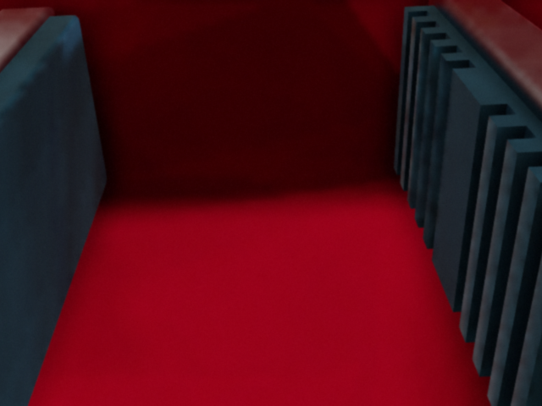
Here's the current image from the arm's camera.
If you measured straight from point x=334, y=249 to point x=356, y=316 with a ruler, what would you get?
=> A string stretched from point x=334, y=249 to point x=356, y=316 would measure 9 mm.
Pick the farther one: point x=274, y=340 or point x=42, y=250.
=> In this photo, of point x=274, y=340 and point x=42, y=250, the more distant one is point x=274, y=340.
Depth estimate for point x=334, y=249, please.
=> The estimated depth of point x=334, y=249 from the camera is 88 mm.
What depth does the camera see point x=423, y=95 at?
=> Looking through the camera, point x=423, y=95 is about 70 mm away.
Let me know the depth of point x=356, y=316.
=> The depth of point x=356, y=316 is 87 mm.
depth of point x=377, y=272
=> The camera is separated from point x=377, y=272 by 87 mm.
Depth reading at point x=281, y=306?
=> Point x=281, y=306 sits 87 mm from the camera.
